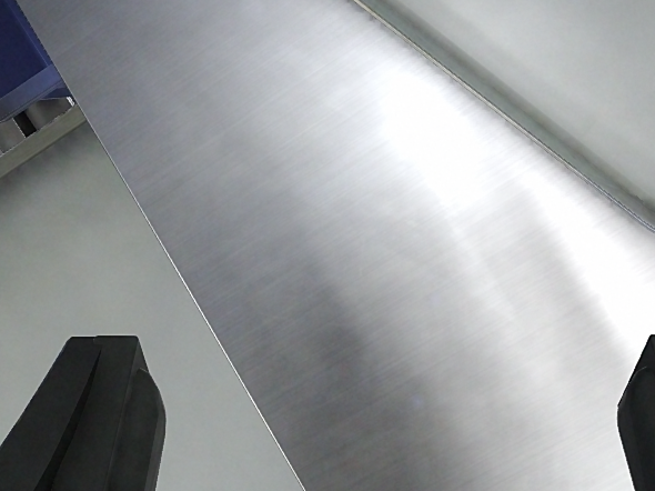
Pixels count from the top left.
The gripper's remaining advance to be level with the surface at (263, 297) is 5.2 in.
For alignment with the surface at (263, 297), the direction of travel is left.
